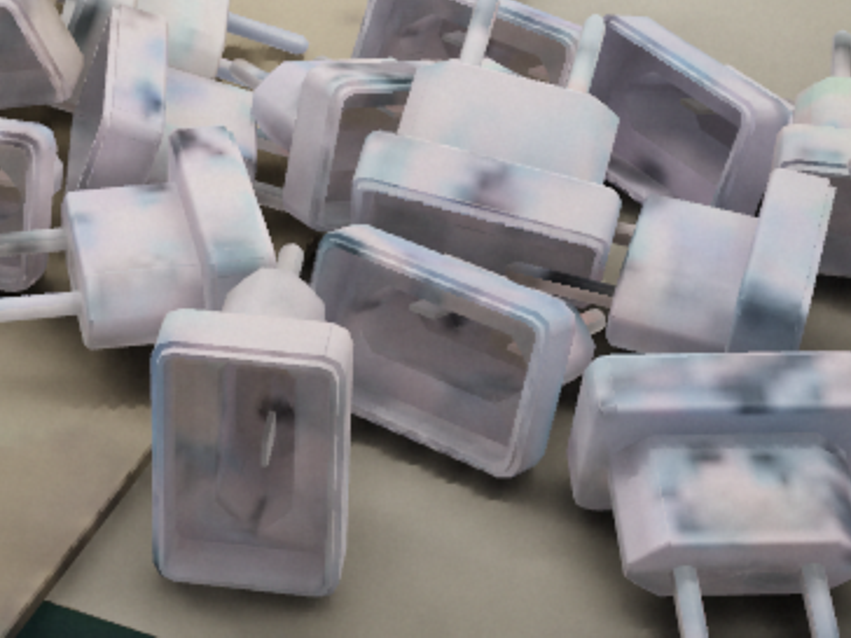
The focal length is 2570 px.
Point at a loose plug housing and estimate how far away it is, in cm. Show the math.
Position in the image: (751, 505)
Edge pixels: (723, 352), (723, 595)
Span in pixels = 595 - 352 = 243 px
Physical span ≈ 3.6 cm
Distance from the camera = focal length × physical span / span in pixels = 2570 × 3.6 / 243 = 38.1 cm
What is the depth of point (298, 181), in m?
0.449
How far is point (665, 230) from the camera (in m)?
0.426
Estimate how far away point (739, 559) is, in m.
0.375
